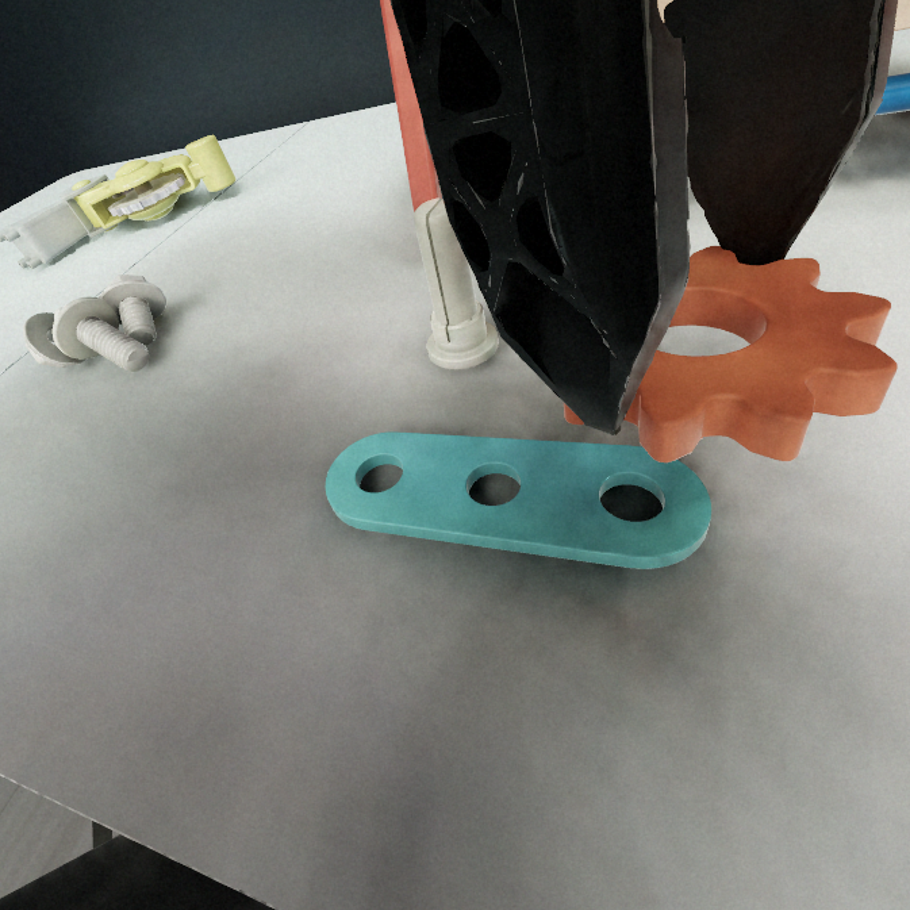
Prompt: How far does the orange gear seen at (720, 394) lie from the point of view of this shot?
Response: 0.08 meters.

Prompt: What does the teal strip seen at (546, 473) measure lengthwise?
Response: 0.10 meters.

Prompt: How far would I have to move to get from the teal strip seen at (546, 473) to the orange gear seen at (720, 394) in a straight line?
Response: 0.07 meters.

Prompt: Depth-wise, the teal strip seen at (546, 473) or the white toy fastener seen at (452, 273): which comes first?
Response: The teal strip.

